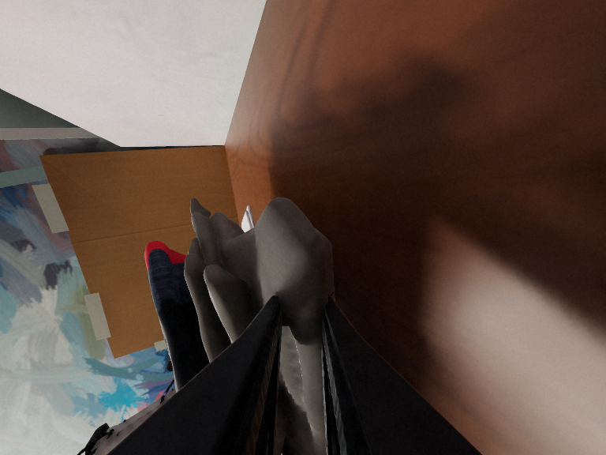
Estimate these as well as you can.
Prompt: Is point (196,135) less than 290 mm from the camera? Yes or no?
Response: No

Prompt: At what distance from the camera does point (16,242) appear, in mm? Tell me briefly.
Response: The estimated depth of point (16,242) from the camera is 714 mm.

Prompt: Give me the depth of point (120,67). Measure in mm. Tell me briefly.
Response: Measured from the camera, point (120,67) is 306 mm away.

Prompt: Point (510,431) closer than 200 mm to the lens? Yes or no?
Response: Yes

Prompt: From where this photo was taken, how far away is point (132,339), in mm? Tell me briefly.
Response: The distance between the lens and point (132,339) is 888 mm.

